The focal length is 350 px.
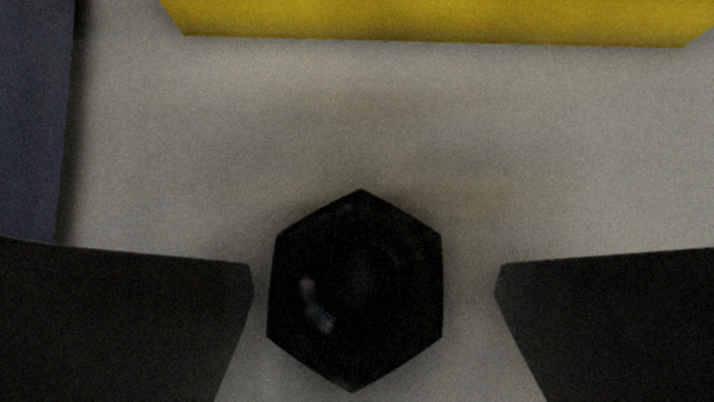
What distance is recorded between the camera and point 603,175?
0.120 m

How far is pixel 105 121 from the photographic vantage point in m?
0.123

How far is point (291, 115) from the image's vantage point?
0.124 m

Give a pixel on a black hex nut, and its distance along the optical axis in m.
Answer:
[357,223], 0.094 m

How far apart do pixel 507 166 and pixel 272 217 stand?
82mm

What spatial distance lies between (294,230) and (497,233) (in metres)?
0.066

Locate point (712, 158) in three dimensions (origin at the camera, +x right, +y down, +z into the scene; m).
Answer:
(0.123, -0.015, 0.121)

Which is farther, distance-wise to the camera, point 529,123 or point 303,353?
point 529,123

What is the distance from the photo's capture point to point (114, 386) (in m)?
0.045

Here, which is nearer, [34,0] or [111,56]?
[34,0]

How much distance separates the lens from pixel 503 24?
120 mm

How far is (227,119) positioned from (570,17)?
0.397 feet

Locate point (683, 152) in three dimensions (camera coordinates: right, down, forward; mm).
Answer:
(113, -17, 121)

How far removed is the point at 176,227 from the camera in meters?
0.115

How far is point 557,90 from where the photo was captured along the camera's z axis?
0.126 meters

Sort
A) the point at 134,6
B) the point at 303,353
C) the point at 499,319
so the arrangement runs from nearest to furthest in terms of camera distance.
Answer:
the point at 303,353 < the point at 499,319 < the point at 134,6

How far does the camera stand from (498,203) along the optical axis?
117 mm

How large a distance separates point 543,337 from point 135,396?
0.247 feet
